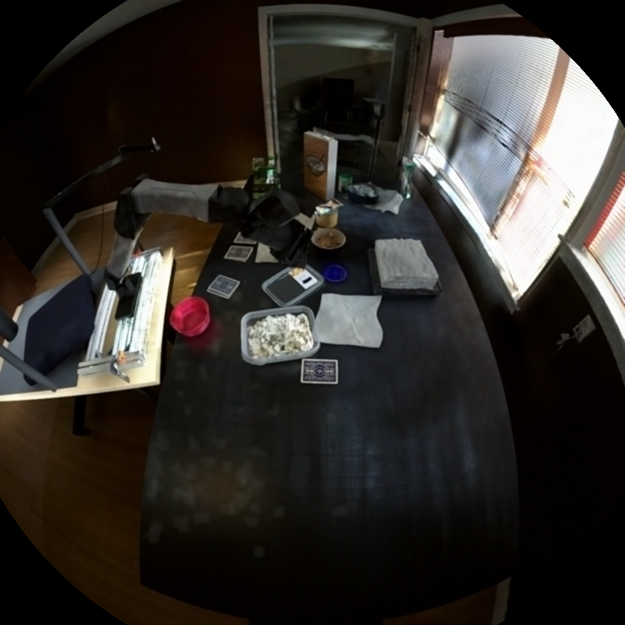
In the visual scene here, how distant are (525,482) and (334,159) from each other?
5.952 ft

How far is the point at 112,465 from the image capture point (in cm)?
94.7

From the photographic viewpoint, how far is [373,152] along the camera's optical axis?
1382mm

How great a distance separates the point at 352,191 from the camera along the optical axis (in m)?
1.045

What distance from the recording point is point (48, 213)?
52.2 centimetres

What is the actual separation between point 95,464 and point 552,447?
2.466 m

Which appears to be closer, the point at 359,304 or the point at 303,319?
the point at 303,319

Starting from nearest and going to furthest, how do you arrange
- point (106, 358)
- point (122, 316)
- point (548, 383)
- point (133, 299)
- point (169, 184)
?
point (169, 184), point (106, 358), point (122, 316), point (133, 299), point (548, 383)

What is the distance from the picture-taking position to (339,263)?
0.809 m

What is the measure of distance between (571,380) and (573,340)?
0.551 ft

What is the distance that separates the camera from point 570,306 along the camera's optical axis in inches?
25.69

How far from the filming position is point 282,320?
0.633m

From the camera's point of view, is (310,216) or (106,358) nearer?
(310,216)

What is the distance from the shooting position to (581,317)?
0.586 metres

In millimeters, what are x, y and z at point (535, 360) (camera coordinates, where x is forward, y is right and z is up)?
(860, 1085, -233)

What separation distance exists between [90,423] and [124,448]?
369 mm

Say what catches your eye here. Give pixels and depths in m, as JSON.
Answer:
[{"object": "black tray", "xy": [430, 294], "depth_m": 0.706}, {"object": "white napkin", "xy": [344, 316], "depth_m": 0.693}, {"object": "cereal box", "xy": [321, 182], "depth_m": 1.024}, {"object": "transparent lid", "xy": [285, 293], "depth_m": 0.735}, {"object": "transparent container", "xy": [251, 353], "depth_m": 0.587}]

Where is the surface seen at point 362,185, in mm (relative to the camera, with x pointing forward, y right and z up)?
(1090, 244, 617)
